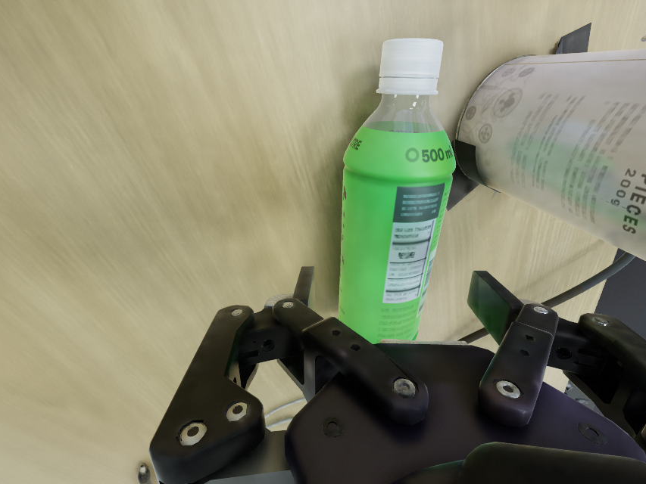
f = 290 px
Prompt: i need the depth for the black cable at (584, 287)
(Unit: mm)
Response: 282

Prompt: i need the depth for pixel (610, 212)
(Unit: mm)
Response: 117

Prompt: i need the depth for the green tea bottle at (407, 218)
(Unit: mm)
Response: 154

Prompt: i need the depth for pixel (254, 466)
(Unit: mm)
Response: 67

